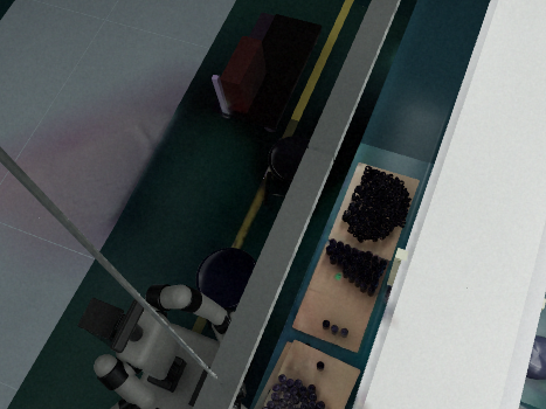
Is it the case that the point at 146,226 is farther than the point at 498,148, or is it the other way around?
the point at 146,226

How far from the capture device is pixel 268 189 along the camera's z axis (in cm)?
340.6

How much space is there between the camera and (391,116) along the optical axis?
2.938m

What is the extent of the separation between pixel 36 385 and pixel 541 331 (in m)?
2.501

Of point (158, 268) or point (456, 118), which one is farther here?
point (158, 268)

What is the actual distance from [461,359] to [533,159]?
843 mm

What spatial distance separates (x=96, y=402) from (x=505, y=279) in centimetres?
215.3

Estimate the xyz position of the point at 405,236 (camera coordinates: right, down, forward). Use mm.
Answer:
(570, 139, 2667)

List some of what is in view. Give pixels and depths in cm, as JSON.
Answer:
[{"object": "tan cardboard sheet", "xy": [341, 306], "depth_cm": 255.8}, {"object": "dark red box", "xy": [241, 82], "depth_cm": 343.1}]

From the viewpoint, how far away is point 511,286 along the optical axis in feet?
7.151

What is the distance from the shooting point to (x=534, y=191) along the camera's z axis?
91.70 inches

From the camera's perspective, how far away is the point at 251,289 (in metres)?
1.381

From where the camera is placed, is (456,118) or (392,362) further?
(456,118)

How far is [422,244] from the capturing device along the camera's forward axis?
2.276 metres

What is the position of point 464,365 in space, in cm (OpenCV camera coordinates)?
(64.5, 54.0, 207.7)

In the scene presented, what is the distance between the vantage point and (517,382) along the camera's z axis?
2.053 m

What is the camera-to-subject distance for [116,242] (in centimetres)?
358.8

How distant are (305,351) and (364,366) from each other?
9.45 inches
